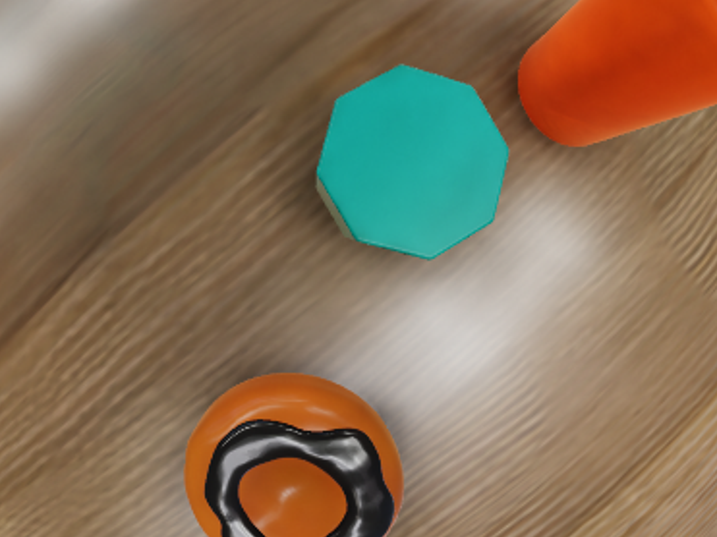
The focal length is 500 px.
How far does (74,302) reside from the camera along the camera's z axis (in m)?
0.132

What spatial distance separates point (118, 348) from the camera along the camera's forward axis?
13.4 centimetres

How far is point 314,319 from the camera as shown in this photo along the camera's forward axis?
5.45 inches

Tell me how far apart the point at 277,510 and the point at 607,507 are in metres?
0.120

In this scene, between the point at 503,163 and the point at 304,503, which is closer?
the point at 503,163

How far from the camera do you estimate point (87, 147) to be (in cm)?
12.8

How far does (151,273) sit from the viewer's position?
0.133m

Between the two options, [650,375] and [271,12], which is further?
[650,375]

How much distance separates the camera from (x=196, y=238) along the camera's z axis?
13.4 cm

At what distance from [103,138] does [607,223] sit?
0.156 metres

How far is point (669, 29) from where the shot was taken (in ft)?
0.212

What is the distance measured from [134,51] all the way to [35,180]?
0.050 m

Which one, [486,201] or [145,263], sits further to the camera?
[145,263]

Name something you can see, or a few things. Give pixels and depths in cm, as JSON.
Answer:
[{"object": "green block", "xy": [408, 159], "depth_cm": 9.6}]

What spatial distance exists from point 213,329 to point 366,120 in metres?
0.075

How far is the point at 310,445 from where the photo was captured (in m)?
0.114

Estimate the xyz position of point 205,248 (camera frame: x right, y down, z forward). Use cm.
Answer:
(-4.3, -0.6, 13.4)

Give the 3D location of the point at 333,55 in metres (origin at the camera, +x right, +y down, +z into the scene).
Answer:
(-0.007, -0.061, 0.133)
